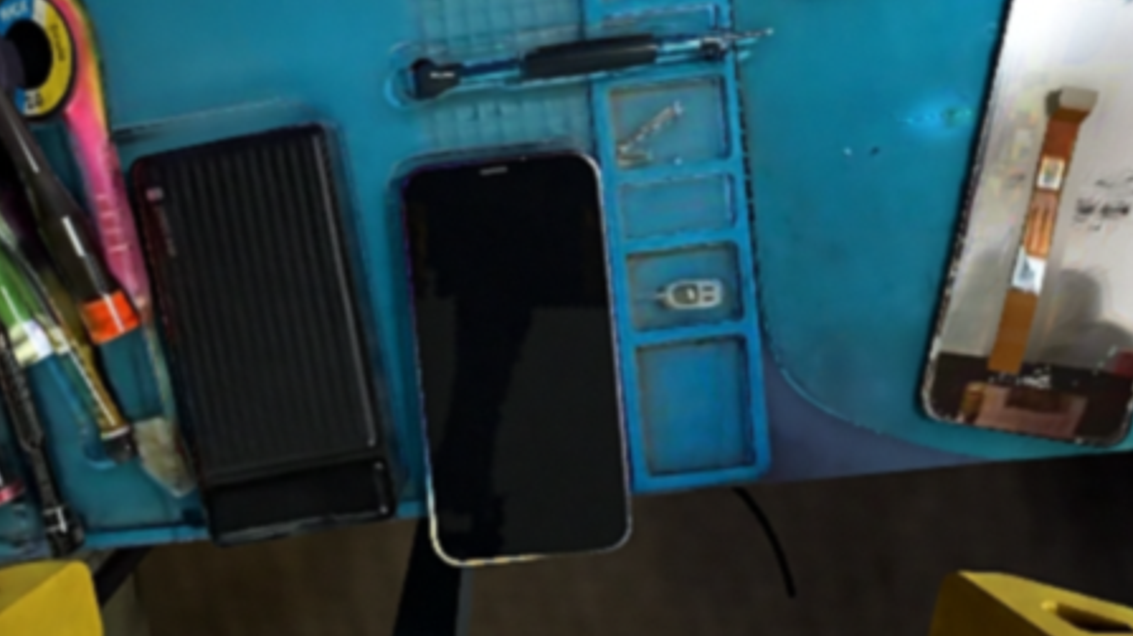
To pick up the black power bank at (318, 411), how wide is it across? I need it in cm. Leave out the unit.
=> 6.7
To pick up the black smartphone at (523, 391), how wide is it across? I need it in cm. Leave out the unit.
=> 6.8
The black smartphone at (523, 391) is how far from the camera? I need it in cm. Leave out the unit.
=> 27.5
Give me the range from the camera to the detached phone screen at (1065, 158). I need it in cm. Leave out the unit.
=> 26.7
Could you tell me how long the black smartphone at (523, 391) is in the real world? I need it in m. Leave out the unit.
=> 0.140
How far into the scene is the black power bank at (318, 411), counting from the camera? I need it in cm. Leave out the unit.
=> 26.1
